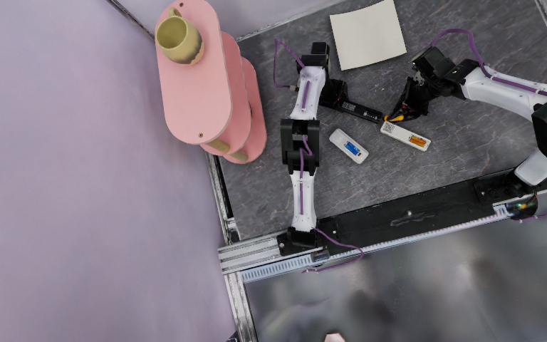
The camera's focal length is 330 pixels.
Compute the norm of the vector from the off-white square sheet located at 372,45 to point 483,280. Looks like 79 centimetres.
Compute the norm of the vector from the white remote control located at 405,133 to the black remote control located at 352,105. Looks like 19 centimetres.
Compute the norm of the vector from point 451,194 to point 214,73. Looks like 77 centimetres.
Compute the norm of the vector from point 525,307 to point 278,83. Looks like 100 centimetres.
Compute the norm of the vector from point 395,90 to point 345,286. Looks like 64 centimetres.
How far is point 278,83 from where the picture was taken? Close to 117 centimetres.
